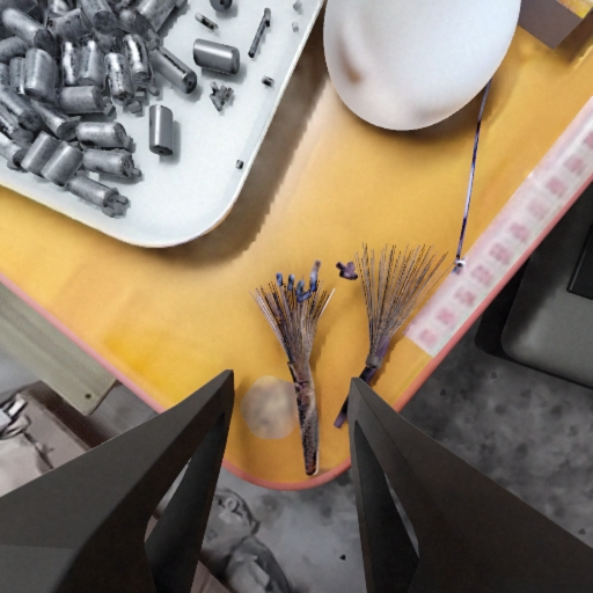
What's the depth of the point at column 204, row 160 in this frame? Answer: 12 centimeters.
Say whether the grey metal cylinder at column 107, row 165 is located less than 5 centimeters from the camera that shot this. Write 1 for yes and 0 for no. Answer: 0
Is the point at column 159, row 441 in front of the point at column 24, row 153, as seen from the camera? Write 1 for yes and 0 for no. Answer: 1
